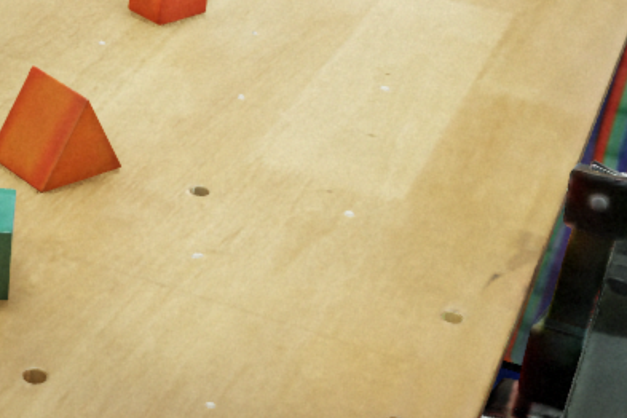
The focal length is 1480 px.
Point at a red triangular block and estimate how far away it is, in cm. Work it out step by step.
Pixel: (55, 114)
Edge pixels: (9, 111), (106, 172)
Apparent size = √((106 − 9)² + (172 − 111)²) = 115 px
Real size ≈ 5.2 cm
Depth = focal length × real size ÷ apparent size = 1480 × 5.2 ÷ 115 = 66.9 cm
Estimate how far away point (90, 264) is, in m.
0.606
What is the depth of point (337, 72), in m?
0.795
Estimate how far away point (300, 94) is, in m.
0.766
